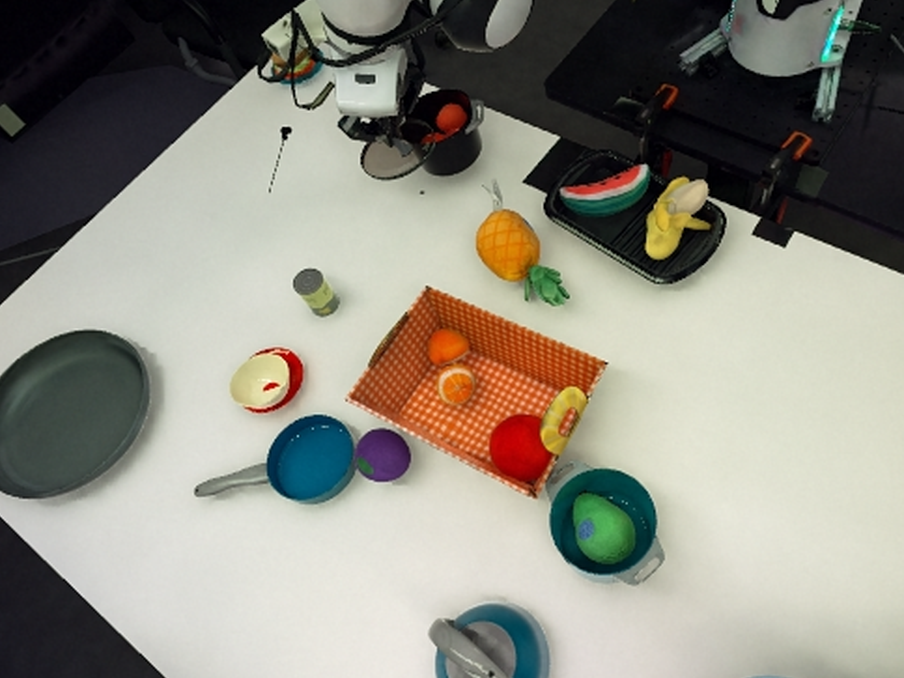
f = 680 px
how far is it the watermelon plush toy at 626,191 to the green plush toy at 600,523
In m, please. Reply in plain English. Roughly 0.471 m.
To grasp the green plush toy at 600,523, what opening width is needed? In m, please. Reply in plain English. About 0.062 m, judging by the image.
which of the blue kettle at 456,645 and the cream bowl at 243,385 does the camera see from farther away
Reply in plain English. It would be the cream bowl.
